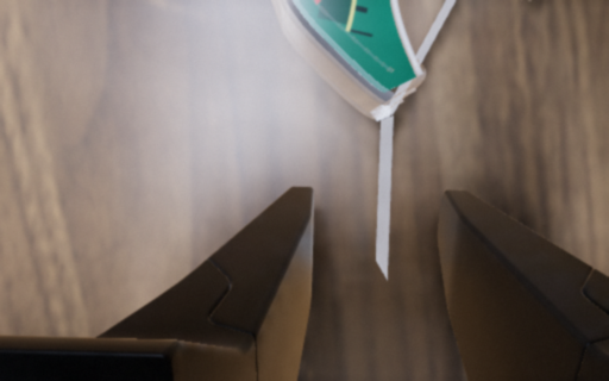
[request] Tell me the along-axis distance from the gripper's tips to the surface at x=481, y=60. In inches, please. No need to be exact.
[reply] 1
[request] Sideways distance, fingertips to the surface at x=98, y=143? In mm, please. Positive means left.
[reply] 57
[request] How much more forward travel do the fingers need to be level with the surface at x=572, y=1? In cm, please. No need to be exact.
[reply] 3
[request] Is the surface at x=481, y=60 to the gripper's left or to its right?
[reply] right
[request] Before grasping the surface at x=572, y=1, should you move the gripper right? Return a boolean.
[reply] True
